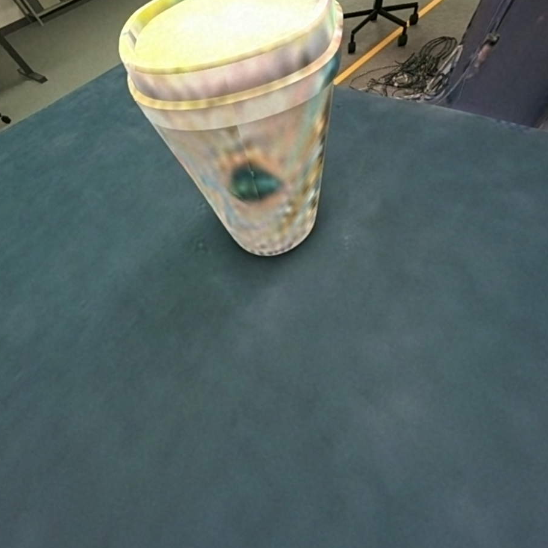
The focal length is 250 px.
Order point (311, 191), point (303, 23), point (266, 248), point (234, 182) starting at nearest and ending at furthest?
point (303, 23), point (234, 182), point (311, 191), point (266, 248)

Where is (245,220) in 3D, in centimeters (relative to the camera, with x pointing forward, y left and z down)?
(11.6, 1.3, -2.8)

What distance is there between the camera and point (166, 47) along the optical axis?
3.05 inches

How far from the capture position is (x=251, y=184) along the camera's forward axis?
0.310ft

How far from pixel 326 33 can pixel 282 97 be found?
0.02 m

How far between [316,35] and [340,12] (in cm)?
3.0

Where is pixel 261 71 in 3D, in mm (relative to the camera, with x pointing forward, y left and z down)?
(63, 3, -53)

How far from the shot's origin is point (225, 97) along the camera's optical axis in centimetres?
6.6

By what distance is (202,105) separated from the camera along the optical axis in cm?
6.7

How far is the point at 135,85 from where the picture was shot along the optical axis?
0.247 ft

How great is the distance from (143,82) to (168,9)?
5.3 cm

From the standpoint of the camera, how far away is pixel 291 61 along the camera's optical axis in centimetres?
6.4

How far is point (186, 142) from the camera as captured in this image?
0.08 m

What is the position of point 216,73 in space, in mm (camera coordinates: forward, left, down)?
(62, 14, -52)

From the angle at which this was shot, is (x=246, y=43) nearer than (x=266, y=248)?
Yes

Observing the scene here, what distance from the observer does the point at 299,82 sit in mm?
66

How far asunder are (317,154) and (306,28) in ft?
0.13

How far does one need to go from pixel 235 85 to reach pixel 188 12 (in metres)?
0.06

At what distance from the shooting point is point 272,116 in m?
0.07

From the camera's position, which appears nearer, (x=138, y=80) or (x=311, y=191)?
(x=138, y=80)

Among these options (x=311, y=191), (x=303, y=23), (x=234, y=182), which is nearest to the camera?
(x=303, y=23)

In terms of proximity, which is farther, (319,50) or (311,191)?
(311,191)

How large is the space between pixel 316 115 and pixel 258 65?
1.09 inches
